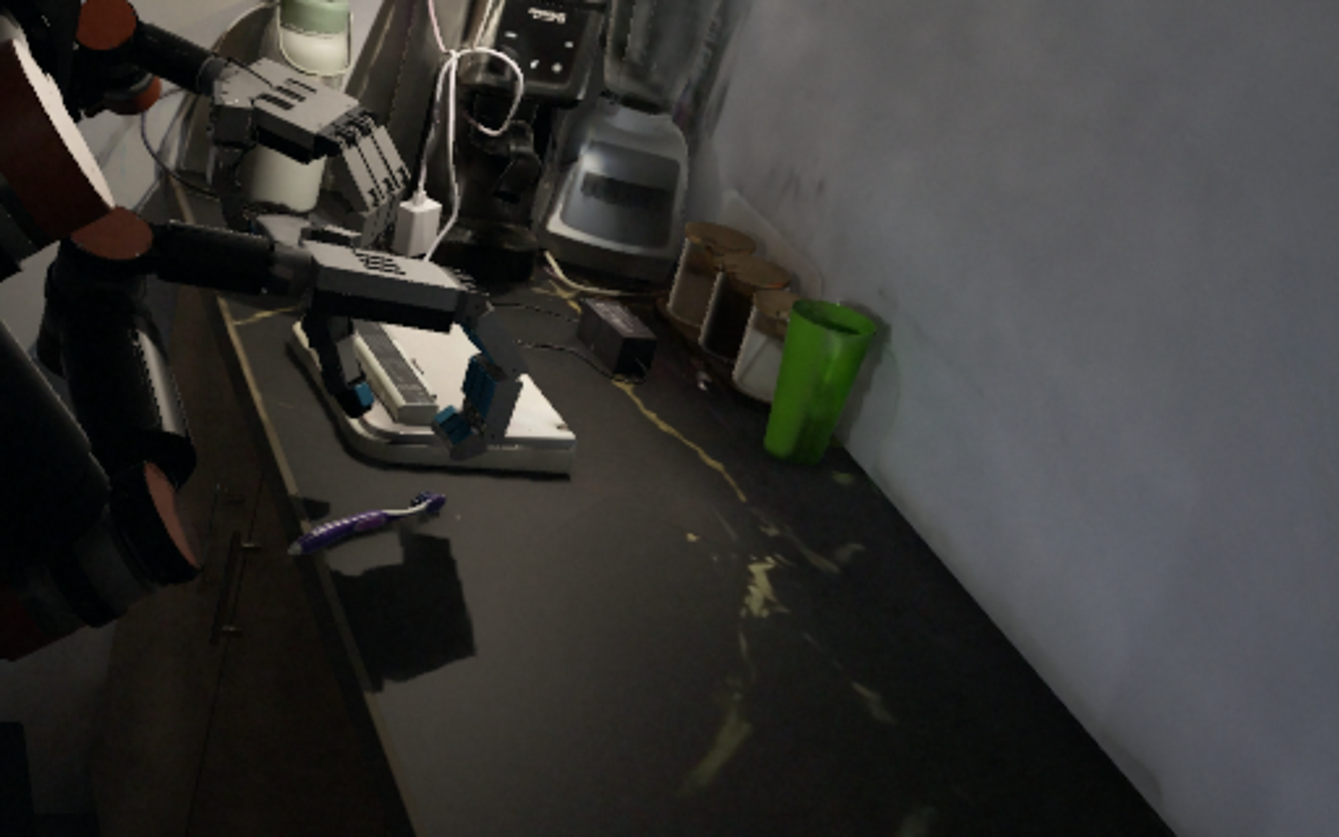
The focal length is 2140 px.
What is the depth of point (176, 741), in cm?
226.9
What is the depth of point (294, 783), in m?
1.811
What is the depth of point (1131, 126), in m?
1.792
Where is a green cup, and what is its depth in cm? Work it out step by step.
Position in the image: (825, 364)
Edge pixels: (803, 465), (836, 303)
Apparent span = √((836 − 803)² + (465 − 303)²) = 165 px
Real span ≈ 16.6 cm
Depth = focal length × real span / apparent span = 2140 × 16.6 / 165 = 215.3 cm
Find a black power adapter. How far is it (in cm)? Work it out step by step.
Position in the image: (602, 325)
Edge pixels: (595, 355), (633, 316)
Apparent span = √((633 − 595)² + (355 − 316)²) = 54 px
Real span ≈ 5.8 cm
Depth = focal length × real span / apparent span = 2140 × 5.8 / 54 = 229.9 cm
